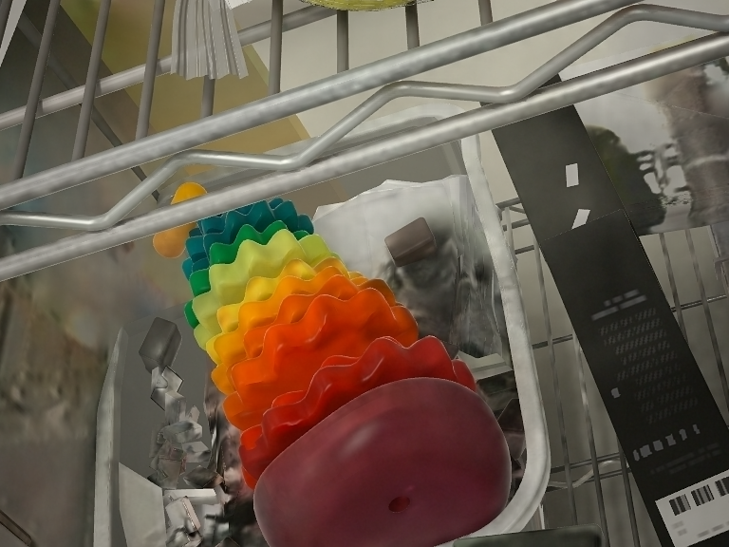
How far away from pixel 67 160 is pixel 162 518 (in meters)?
0.276

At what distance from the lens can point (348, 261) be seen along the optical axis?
98.8cm

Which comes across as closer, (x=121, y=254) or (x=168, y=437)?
(x=168, y=437)

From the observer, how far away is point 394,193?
1.010 m

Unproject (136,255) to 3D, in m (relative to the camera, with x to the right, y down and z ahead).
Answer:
(-0.178, -0.014, 1.046)

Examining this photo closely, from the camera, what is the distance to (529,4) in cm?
151.5

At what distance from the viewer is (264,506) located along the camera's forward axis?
750 millimetres

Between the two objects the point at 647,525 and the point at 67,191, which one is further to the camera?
the point at 647,525

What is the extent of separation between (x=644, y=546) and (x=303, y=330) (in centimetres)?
40.6

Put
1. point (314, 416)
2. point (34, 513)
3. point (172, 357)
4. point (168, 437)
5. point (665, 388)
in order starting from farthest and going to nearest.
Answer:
point (172, 357)
point (168, 437)
point (34, 513)
point (665, 388)
point (314, 416)

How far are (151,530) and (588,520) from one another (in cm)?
37.6

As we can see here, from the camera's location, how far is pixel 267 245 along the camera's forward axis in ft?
2.817

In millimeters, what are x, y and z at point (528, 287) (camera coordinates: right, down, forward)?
(155, 13, 1255)

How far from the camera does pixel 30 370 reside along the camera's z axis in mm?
896

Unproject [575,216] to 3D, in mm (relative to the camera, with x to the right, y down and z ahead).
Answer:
(147, -40, 923)

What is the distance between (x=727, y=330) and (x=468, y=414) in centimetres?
46.9

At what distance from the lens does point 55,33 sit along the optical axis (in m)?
0.997

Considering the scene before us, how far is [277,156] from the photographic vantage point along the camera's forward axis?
1.173ft

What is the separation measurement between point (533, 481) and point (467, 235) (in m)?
0.237

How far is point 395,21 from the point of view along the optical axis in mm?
1594

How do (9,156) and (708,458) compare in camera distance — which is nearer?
(708,458)

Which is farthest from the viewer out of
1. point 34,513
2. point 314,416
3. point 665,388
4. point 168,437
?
point 168,437

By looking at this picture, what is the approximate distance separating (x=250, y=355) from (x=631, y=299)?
0.248 m
